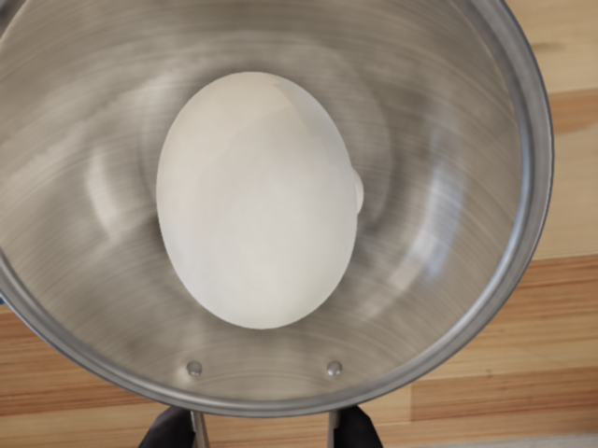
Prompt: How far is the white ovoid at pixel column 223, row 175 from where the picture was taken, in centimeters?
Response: 5.8cm

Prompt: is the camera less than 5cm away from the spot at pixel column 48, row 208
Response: No

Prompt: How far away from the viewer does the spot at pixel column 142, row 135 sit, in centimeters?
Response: 8.9cm

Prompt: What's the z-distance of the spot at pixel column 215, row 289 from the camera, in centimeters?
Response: 6.5cm

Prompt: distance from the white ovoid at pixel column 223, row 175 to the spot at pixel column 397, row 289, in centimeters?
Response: 5.7cm

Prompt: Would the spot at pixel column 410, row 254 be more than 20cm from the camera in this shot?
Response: No

